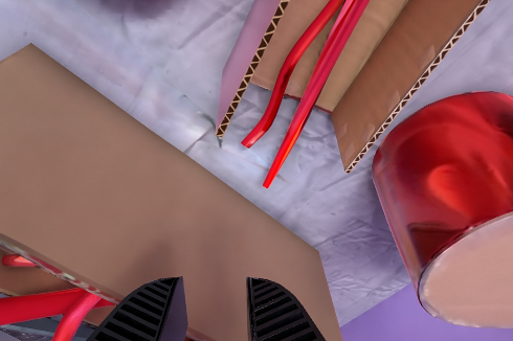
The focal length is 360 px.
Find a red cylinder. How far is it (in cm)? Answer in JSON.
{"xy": [472, 241], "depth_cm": 20.4}
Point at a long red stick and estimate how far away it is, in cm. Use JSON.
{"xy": [340, 31], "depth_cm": 22.1}
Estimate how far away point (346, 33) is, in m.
0.22
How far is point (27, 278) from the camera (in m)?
0.38
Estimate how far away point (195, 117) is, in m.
0.28
